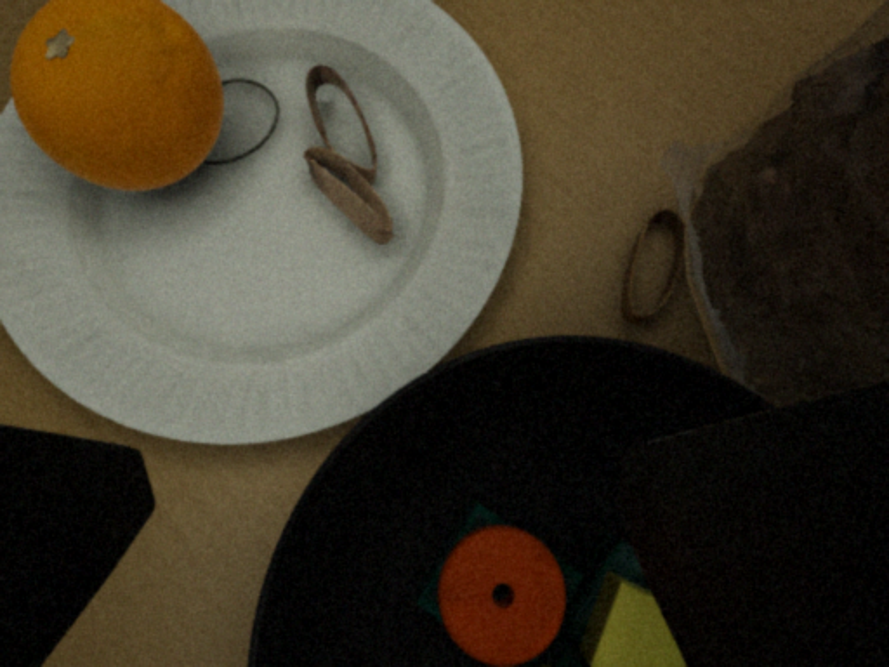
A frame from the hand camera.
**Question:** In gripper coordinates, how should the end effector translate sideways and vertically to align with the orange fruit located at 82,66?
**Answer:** 11.5 cm to the left, 6.2 cm up

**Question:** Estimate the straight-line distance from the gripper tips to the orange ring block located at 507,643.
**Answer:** 10.3 cm

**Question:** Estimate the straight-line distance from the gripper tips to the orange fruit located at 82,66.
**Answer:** 19.0 cm

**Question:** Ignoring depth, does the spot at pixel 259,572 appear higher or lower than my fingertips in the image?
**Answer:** lower

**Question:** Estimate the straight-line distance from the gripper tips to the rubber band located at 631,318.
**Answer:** 16.6 cm

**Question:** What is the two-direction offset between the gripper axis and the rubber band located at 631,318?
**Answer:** 8.7 cm to the right, 3.2 cm down

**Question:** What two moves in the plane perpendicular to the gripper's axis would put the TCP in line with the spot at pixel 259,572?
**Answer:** 6.1 cm to the left, 11.1 cm down

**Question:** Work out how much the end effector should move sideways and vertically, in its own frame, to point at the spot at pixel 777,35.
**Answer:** 17.7 cm to the right, 7.9 cm up

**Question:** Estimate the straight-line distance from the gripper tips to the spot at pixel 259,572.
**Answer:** 14.9 cm

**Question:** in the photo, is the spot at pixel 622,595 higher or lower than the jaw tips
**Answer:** lower

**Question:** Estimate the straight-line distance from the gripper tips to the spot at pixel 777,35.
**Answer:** 30.8 cm

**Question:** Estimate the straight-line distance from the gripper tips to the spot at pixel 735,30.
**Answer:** 29.9 cm

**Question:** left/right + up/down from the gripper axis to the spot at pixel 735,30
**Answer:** 15.6 cm to the right, 8.1 cm up

